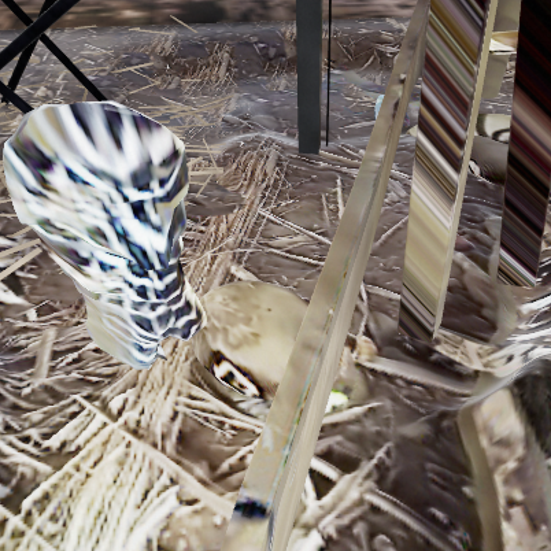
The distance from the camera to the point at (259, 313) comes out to 0.673 meters.
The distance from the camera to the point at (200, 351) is 0.665 meters.
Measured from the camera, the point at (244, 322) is 0.663 meters away.
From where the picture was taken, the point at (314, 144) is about 1.103 meters away.
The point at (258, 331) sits 0.656 meters from the camera.
